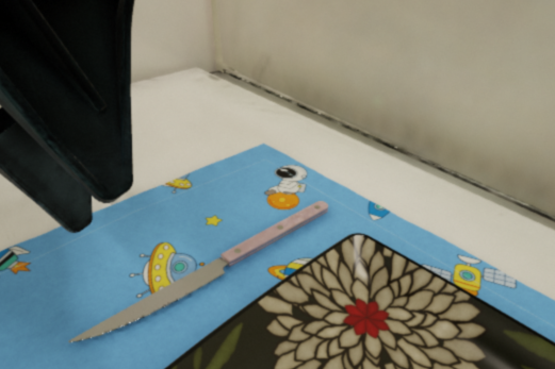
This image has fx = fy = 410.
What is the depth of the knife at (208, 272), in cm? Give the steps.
Physical span ~ 21.8 cm
Edges: (93, 338), (328, 204)
Span in the image = sqrt((328 - 93)**2 + (338 - 204)**2) = 271 px
Depth = focal length * physical span / span in the image = 410 * 21.8 / 271 = 33.0 cm
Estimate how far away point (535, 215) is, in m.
0.416
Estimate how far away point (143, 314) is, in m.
0.280
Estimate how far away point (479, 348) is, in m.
0.259
